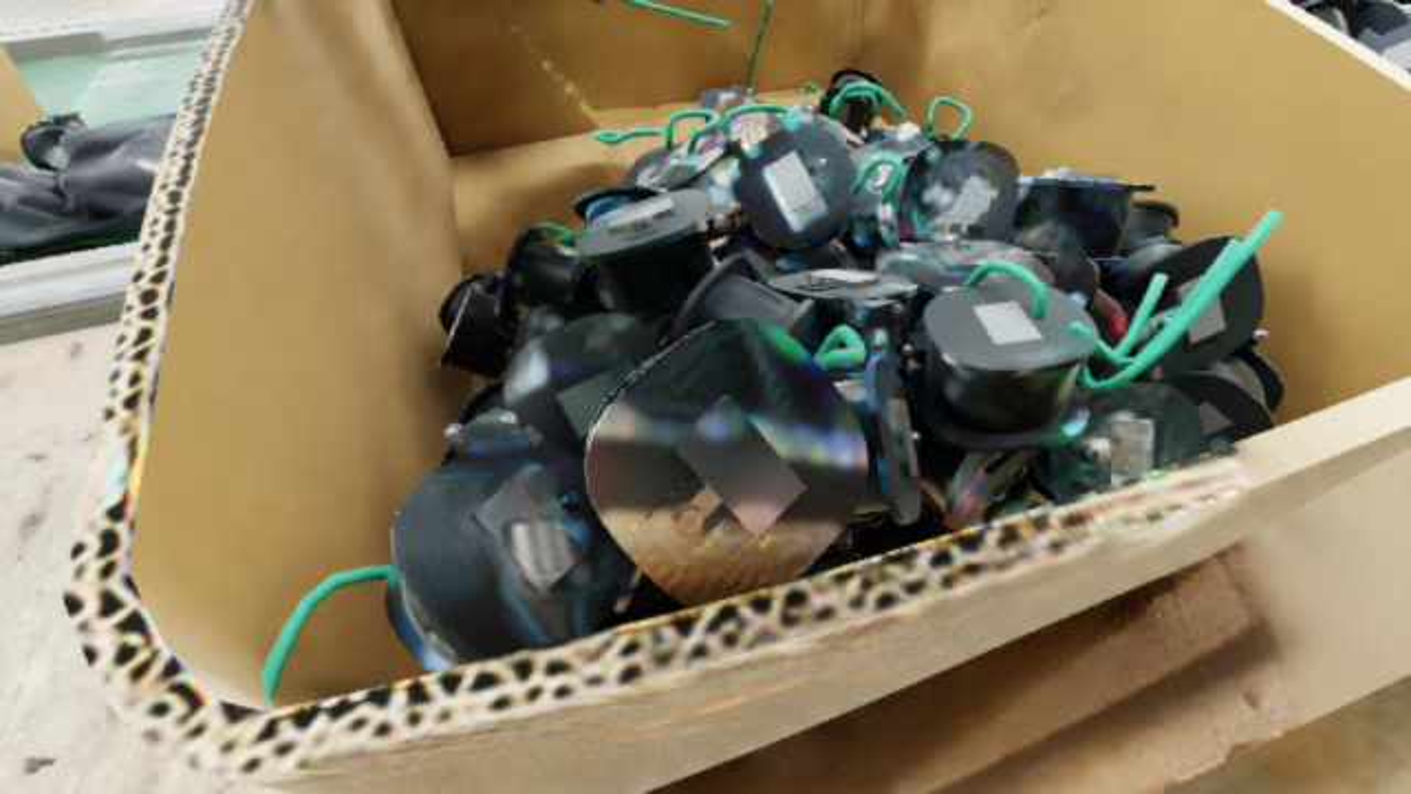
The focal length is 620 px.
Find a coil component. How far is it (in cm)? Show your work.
Location: (779, 186)
Edges: (747, 221), (844, 146)
Size in pixels = sqrt((844 - 747)^2 + (221 - 146)^2) = 123 px
Physical size ≈ 3.6 cm
Depth = focal length * physical size / size in pixels = 620 * 3.6 / 123 = 18.1 cm
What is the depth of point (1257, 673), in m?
0.21
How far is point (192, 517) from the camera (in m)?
0.09
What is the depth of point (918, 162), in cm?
17.4
